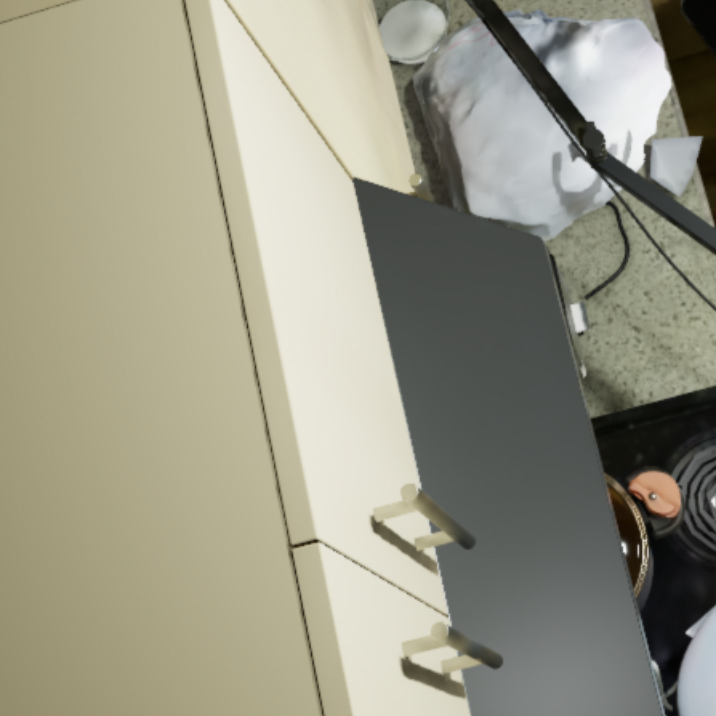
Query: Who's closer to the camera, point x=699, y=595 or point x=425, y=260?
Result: point x=425, y=260
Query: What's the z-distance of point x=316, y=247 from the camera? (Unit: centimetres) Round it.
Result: Roughly 123 cm.
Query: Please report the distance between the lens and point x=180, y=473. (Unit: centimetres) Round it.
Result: It's 104 cm away.
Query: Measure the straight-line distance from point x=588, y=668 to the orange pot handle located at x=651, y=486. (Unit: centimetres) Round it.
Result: Approximately 75 cm.
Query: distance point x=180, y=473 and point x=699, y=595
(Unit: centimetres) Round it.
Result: approx 133 cm
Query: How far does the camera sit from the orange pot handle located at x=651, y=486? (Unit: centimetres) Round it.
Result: That's 213 cm.
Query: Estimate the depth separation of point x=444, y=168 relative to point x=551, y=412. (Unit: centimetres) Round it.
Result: Just about 96 cm.
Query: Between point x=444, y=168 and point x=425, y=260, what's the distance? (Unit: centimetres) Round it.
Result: My estimate is 98 cm.
